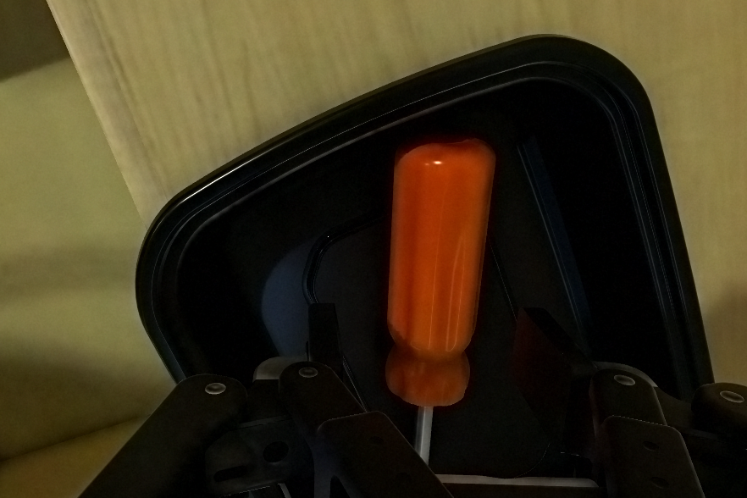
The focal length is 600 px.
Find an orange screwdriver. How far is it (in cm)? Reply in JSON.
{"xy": [439, 164], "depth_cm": 16.9}
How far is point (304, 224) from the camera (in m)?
0.203
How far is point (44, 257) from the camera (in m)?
0.387
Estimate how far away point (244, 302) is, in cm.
20.9
